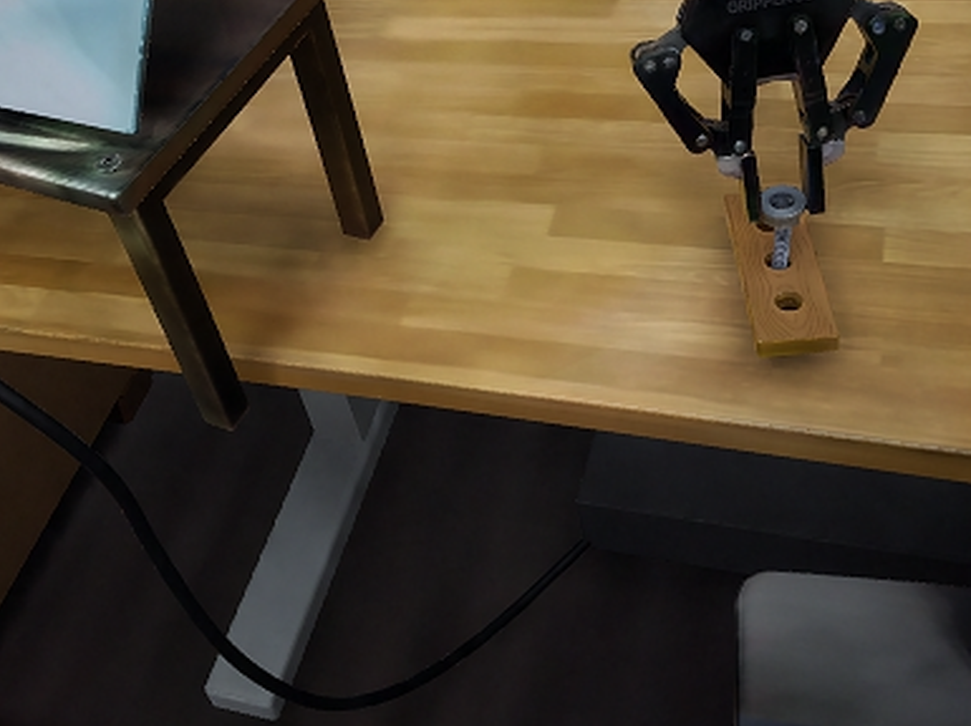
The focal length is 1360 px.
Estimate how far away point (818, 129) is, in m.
0.673
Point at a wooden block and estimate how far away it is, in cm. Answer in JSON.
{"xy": [747, 245], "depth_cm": 74.5}
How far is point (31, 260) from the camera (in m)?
0.915
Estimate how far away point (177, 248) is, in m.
0.683
